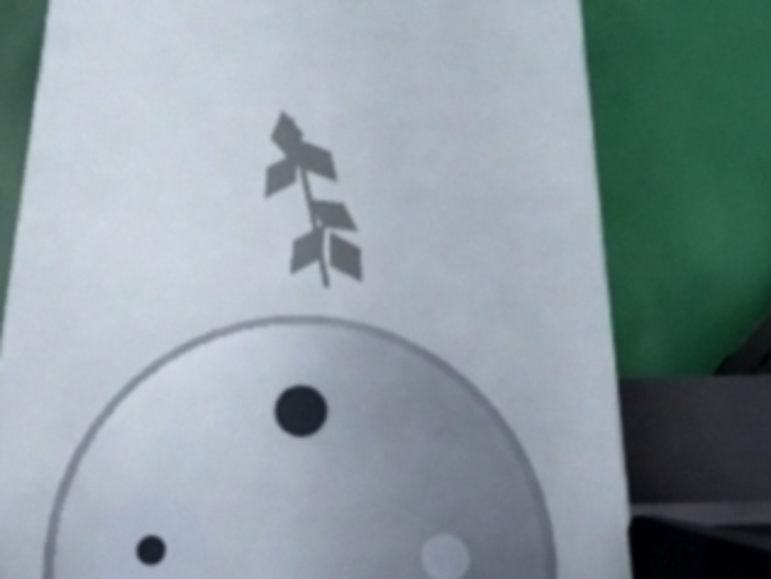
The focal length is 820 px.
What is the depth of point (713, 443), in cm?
11.5
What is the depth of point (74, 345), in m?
0.096
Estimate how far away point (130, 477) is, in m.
0.090
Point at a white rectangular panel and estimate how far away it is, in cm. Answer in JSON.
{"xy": [330, 174], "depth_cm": 10.2}
